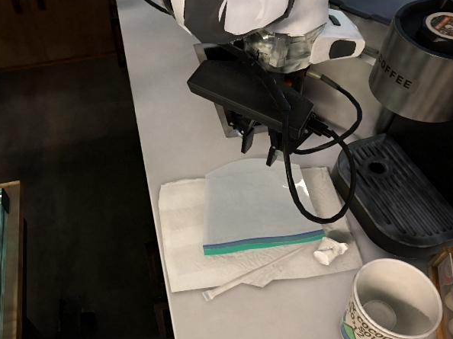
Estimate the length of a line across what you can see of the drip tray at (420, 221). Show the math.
Real size ≈ 19.7 cm
Edges: (350, 142), (439, 244)
Apparent size = √((439 − 350)² + (244 − 142)²) = 135 px
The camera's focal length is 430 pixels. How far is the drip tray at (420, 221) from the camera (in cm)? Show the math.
Distance = focal length × real size / apparent size = 430 × 19.7 / 135 = 62.7 cm
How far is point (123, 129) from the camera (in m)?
2.014
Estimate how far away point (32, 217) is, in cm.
173.5
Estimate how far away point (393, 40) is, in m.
0.484
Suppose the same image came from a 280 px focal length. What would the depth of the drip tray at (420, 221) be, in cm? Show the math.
Distance = focal length × real size / apparent size = 280 × 19.7 / 135 = 40.9 cm
